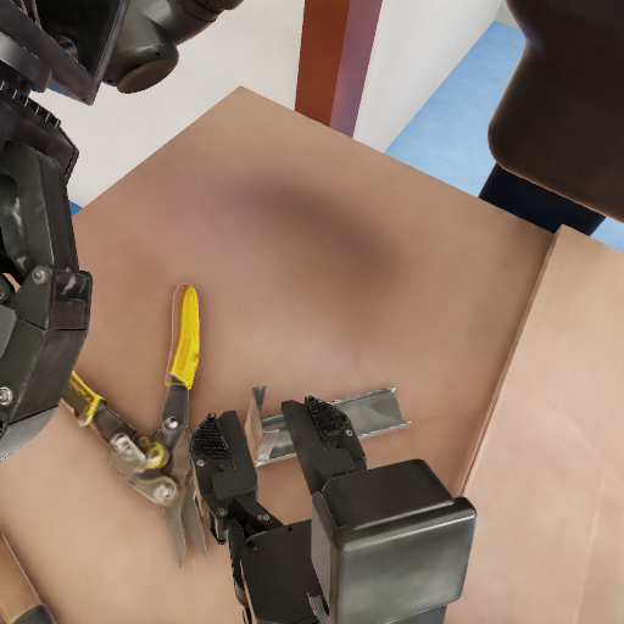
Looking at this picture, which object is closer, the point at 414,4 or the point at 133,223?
the point at 133,223

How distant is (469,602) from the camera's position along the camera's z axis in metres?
0.35

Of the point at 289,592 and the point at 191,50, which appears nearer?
the point at 289,592

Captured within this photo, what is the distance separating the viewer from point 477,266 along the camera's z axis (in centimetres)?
54.7

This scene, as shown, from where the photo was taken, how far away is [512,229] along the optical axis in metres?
0.58

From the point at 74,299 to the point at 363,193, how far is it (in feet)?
1.51

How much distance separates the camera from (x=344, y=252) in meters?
0.54

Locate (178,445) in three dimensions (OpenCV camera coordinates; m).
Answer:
(-0.105, 0.105, 0.389)

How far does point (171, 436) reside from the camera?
388mm

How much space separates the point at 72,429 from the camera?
1.305 feet

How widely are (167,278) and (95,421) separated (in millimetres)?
159

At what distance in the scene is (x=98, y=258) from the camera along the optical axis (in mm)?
493

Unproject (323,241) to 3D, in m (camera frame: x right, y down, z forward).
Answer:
(0.013, -0.077, 0.540)

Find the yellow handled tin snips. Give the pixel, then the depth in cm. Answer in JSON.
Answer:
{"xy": [160, 483], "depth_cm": 36.6}

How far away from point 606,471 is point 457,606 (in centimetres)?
17.6

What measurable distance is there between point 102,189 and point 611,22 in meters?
1.25

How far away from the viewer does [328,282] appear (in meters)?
0.51

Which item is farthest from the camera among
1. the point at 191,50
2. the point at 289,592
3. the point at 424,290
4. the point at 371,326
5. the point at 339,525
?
the point at 191,50
